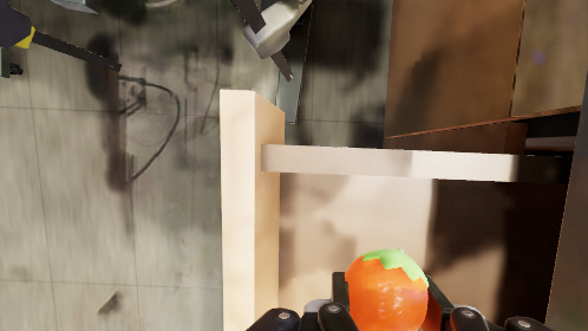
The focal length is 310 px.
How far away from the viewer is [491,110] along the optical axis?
0.286 metres

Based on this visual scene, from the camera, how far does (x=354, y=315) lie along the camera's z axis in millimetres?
131

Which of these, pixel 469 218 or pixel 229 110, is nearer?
pixel 229 110

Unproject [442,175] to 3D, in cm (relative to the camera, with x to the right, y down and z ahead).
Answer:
(9.0, 0.7, 17.6)

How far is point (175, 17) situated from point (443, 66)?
0.909 meters

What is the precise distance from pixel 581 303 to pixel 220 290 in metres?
1.126

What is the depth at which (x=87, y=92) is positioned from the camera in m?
1.124

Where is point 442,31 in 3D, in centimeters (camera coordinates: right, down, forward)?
(22.1, -19.3, 45.3)

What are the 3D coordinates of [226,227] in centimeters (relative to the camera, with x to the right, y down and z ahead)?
(-3.7, 3.7, 18.0)

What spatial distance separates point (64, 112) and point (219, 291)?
0.779 m

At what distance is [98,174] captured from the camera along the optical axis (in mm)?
1138

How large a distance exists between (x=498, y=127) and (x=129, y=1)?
1.159 m

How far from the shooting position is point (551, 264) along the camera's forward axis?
0.233m

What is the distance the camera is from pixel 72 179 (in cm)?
115.1

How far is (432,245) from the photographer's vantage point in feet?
0.805

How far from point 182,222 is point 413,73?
0.884 m

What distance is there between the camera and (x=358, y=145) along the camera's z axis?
40.04 inches

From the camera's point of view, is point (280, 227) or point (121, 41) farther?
point (121, 41)

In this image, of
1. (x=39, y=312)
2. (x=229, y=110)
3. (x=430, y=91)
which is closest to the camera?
(x=229, y=110)

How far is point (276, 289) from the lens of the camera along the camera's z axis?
0.258 metres

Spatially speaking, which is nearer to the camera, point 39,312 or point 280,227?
point 280,227

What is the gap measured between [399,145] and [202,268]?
817 millimetres

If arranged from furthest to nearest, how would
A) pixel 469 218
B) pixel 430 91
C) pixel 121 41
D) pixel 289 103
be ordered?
pixel 121 41
pixel 289 103
pixel 430 91
pixel 469 218
